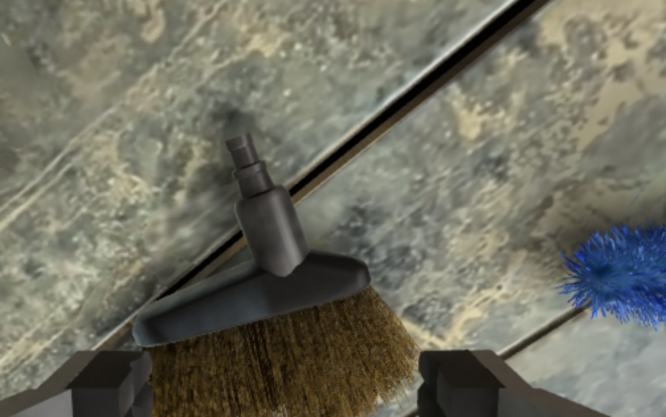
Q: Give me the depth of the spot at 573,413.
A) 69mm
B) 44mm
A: A
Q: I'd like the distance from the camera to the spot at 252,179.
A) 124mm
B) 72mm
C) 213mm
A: C
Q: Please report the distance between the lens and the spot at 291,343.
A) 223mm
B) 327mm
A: A
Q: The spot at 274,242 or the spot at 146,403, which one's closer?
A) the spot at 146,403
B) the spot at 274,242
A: A
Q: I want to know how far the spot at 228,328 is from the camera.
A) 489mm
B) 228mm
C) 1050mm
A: B
